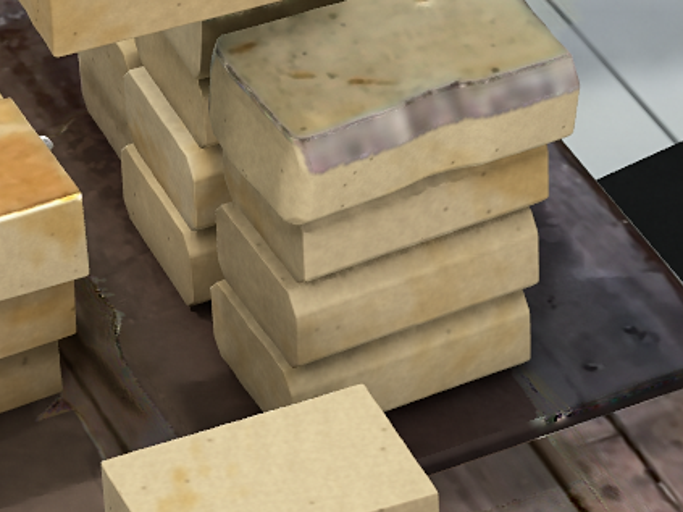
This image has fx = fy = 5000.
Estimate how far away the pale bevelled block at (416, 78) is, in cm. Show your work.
Real size ~ 16.8 cm
Opposite edges: (219, 143), (553, 34)
Size in the image = sqrt((553 - 219)**2 + (143 - 34)**2) = 351 px
Depth = focal length * real size / size in the image = 5000 * 16.8 / 351 = 239.3 cm
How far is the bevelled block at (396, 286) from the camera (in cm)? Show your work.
Real size ~ 14.4 cm
Opposite edges: (228, 283), (519, 289)
Size in the image = sqrt((519 - 228)**2 + (289 - 283)**2) = 291 px
Depth = focal length * real size / size in the image = 5000 * 14.4 / 291 = 247.4 cm
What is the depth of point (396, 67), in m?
2.37
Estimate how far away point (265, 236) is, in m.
2.42
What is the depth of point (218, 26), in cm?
241.9
